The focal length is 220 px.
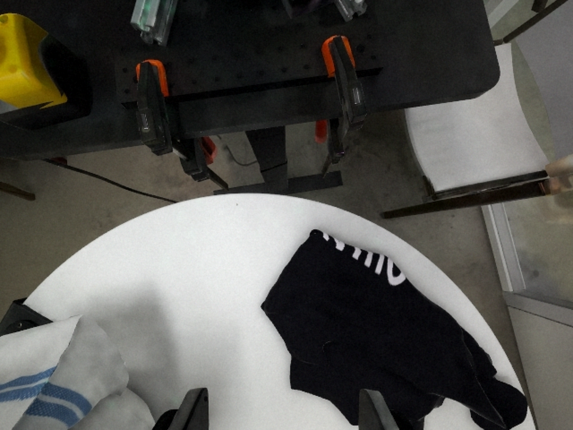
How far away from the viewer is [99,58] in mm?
261

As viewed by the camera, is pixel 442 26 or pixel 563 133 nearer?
pixel 442 26

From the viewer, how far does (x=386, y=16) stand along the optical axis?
0.862 feet

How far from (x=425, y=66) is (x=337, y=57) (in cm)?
11.3

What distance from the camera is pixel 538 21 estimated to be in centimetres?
62.8

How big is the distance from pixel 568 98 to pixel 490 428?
855 millimetres

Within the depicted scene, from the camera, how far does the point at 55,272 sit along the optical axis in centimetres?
35.4

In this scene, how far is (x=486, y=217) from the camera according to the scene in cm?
105.5

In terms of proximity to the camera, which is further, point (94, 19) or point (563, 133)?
point (563, 133)

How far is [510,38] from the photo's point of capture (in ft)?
2.26

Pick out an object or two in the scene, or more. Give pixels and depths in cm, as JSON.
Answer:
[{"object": "black shirt", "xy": [424, 363], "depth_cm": 30.1}]

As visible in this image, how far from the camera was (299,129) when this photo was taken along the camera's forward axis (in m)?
1.10

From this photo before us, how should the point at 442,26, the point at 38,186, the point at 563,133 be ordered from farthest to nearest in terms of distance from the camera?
the point at 38,186 > the point at 563,133 > the point at 442,26

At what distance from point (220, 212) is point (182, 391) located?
28.1cm

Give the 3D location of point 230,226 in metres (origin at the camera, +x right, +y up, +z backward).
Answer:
(-0.092, -0.018, -0.360)

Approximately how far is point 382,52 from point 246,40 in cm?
15.5

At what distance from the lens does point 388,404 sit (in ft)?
1.01

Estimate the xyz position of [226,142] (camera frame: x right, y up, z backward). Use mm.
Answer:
(-297, 360, -1094)
